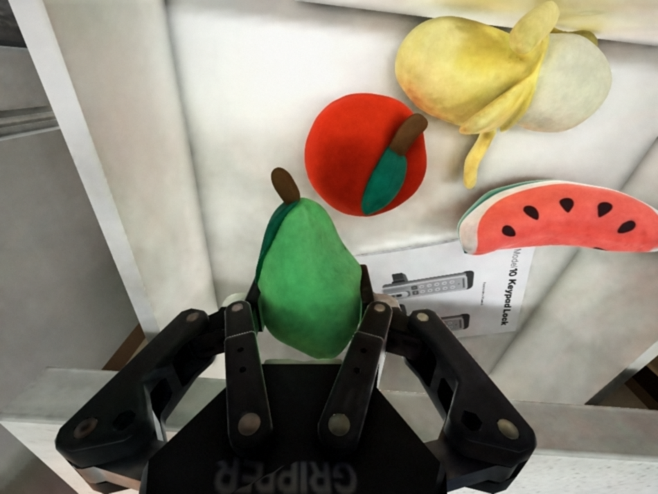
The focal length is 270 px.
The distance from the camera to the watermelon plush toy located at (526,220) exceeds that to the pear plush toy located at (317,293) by 71 mm.
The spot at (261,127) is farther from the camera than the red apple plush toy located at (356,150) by 65 mm.
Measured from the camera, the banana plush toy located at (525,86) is 140 mm away.
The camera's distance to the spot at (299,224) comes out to 123 mm.
